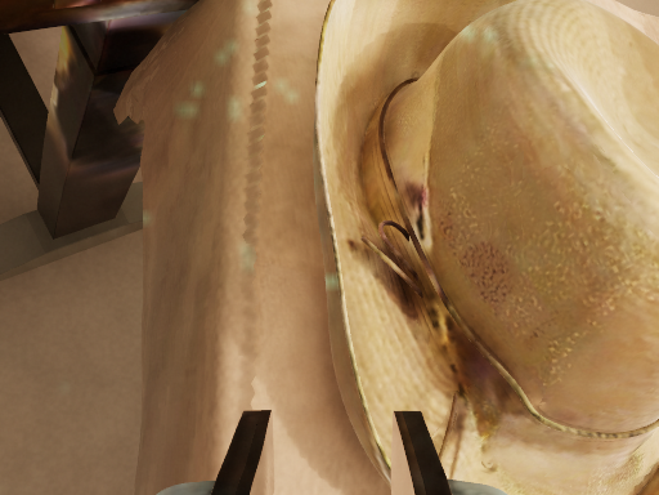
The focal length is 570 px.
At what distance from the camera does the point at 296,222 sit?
0.893 ft

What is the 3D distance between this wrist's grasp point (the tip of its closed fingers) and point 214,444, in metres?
0.11

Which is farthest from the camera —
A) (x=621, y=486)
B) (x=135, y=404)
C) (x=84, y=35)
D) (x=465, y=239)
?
(x=135, y=404)

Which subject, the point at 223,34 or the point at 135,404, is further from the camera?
the point at 135,404

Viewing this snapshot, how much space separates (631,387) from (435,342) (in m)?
0.08

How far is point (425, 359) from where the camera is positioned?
252 millimetres

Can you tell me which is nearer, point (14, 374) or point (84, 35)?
point (84, 35)

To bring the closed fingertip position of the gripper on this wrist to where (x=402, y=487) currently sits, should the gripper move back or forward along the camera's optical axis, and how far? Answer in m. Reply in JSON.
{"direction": "back", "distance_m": 0.019}

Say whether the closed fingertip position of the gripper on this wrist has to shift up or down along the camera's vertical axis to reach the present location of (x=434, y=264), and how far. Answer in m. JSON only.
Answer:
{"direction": "up", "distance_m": 0.041}

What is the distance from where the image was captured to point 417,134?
26.0cm

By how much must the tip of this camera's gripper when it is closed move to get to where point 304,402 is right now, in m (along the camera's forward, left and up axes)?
(0.107, 0.011, -0.018)

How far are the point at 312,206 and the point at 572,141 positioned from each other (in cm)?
12.7

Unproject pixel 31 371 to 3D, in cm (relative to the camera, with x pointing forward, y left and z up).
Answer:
(88.0, 46.2, -19.3)

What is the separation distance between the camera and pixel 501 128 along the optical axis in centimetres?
21.0

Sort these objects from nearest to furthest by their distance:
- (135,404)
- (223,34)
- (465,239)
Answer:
(465,239)
(223,34)
(135,404)

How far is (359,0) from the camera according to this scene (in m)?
0.24

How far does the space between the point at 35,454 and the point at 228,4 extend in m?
0.79

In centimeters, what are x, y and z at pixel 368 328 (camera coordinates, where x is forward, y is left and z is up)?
(24.1, -1.7, -3.4)

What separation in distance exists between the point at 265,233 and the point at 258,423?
5.67 inches

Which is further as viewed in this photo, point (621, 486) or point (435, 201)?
point (621, 486)

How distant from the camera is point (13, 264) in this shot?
0.85 metres

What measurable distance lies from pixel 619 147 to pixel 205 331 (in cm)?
18.4

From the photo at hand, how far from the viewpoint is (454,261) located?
0.761 feet

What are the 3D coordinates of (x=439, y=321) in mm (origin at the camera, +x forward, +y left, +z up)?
(246, -48, -32)

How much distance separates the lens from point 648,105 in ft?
0.86

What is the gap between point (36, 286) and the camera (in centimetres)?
92.1

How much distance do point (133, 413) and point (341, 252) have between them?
0.81 m
